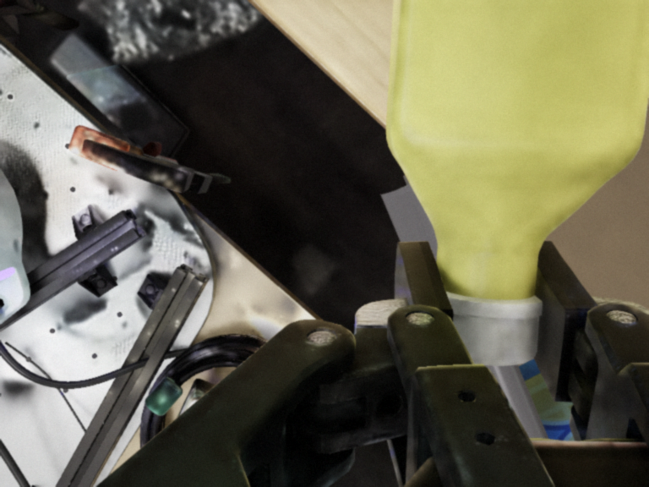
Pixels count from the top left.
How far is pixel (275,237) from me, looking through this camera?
137 centimeters
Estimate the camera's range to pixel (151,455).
9 centimeters
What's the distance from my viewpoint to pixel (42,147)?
56 centimeters
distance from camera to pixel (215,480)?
9 centimeters
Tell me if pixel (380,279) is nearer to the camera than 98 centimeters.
no
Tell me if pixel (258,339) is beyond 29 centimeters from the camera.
yes
